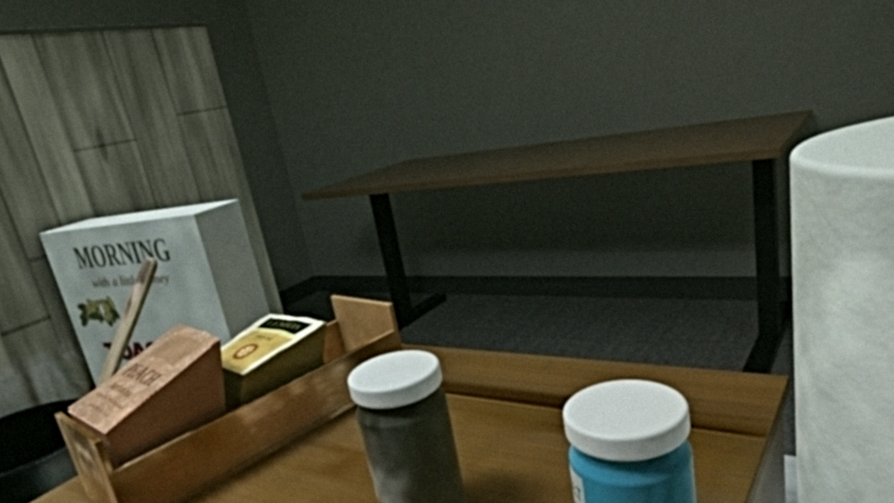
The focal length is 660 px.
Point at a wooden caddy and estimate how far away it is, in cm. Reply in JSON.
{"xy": [281, 420], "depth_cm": 42.8}
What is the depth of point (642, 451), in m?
0.213
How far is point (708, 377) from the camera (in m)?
0.412
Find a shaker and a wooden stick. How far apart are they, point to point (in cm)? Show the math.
Shaker: at (409, 489), depth ≈ 29.6 cm
Wooden stick: at (146, 276), depth ≈ 49.6 cm
Offset in the image plane ≈ 23.0 cm
Depth offset = 49.6 - 29.6 = 20.0 cm
Straight-line distance = √(offset in the image plane² + depth offset²) = √(23.0² + 20.0²) = 30.5 cm
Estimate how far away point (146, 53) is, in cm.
71.2
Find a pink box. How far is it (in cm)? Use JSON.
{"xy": [178, 378], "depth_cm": 37.5}
